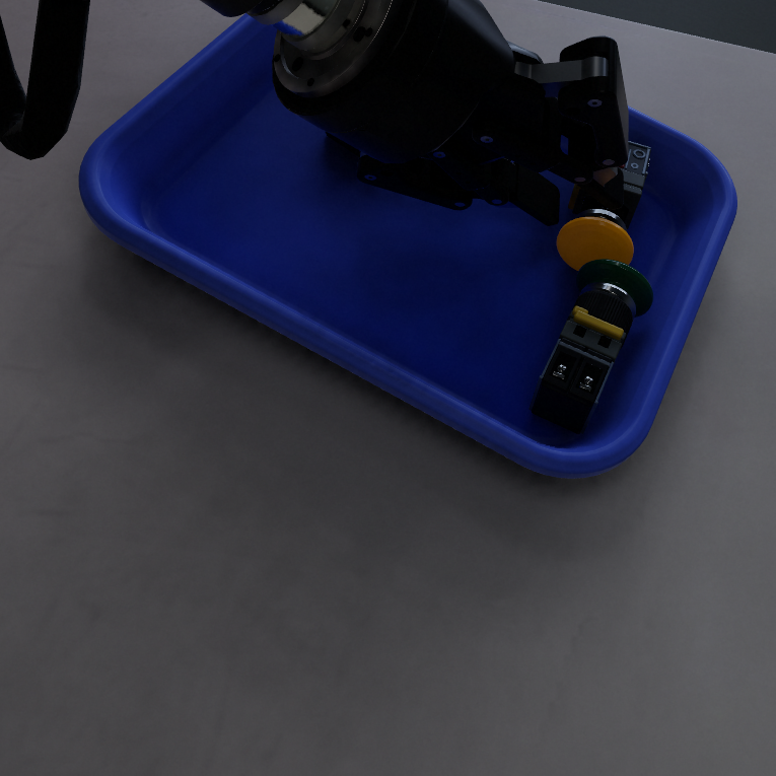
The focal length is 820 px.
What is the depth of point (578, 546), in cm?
35.1
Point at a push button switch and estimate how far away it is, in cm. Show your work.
Location: (579, 379)
Edge pixels: (553, 422), (626, 263)
Span in pixels = √((626 - 553)² + (422 - 263)²) = 175 px
Real span ≈ 8.2 cm
Depth = focal length × real span / span in pixels = 820 × 8.2 / 175 = 38.4 cm
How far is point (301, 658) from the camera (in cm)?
30.5
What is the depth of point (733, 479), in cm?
38.4
